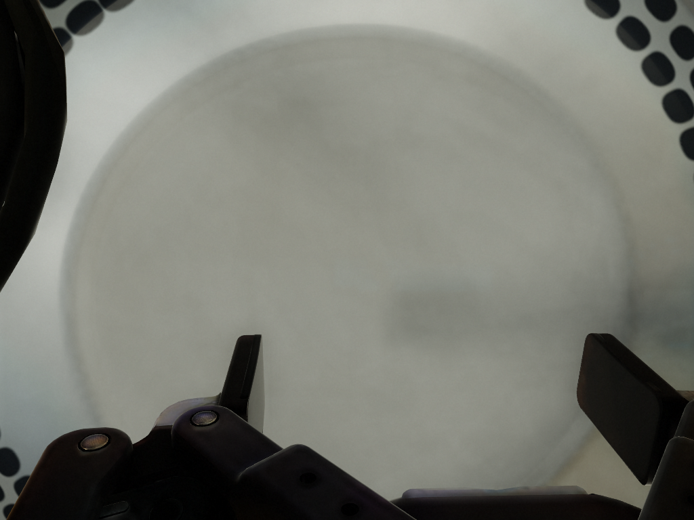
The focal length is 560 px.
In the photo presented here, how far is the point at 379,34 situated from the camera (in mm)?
158

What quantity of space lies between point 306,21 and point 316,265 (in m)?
0.071

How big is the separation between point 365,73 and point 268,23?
1.18 inches

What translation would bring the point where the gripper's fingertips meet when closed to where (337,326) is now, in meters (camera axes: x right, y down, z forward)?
(-0.024, -0.004, 0.017)

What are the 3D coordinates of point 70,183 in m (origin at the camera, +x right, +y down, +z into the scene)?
(-0.080, -0.022, 0.163)

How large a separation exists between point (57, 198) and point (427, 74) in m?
0.113

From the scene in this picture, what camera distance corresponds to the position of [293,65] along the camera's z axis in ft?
0.523

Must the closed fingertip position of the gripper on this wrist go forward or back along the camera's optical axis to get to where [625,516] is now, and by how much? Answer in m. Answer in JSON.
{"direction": "back", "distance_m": 0.081}

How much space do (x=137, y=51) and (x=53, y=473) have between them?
10.7cm

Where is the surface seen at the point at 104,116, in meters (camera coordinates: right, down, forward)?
(-0.068, -0.040, 0.157)

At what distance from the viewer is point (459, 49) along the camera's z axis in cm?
16.0

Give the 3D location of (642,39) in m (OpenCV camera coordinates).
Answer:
(0.077, -0.058, 0.148)

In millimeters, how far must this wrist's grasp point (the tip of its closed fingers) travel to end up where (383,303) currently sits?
21

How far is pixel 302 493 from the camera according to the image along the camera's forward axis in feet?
0.260

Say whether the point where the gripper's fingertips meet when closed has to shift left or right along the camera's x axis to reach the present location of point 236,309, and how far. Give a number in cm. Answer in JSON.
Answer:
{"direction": "left", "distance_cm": 5.6}

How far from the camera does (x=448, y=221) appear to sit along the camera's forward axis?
0.175 m

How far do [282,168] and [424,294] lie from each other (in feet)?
0.198

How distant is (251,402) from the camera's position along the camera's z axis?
119 mm

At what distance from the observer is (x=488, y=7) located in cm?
15.1

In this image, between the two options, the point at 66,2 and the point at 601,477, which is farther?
the point at 601,477

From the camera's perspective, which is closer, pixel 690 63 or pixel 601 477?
pixel 690 63

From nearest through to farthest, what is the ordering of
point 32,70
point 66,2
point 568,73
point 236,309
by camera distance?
point 32,70 < point 66,2 < point 568,73 < point 236,309

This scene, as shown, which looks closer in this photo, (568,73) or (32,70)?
(32,70)

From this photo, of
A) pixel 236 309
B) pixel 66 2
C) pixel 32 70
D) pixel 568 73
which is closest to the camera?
pixel 32 70

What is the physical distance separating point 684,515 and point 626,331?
0.122 m

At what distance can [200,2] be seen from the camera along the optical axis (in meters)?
0.144

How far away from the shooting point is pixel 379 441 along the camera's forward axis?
19.6 centimetres
